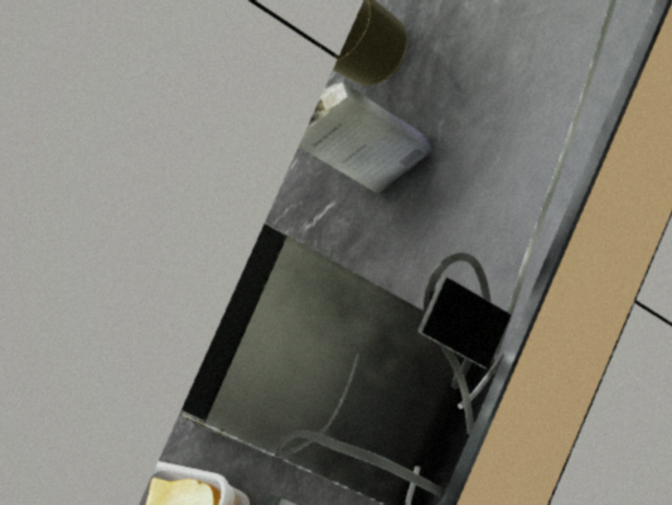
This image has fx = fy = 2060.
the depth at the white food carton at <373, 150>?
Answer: roughly 2.55 metres
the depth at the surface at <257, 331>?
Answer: roughly 2.16 metres
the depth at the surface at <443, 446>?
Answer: roughly 2.38 metres
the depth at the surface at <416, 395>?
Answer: roughly 2.33 metres
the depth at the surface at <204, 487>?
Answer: roughly 2.56 metres
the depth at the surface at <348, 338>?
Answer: roughly 2.24 metres
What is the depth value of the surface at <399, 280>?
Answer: roughly 2.53 metres
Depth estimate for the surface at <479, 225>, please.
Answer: roughly 2.47 metres
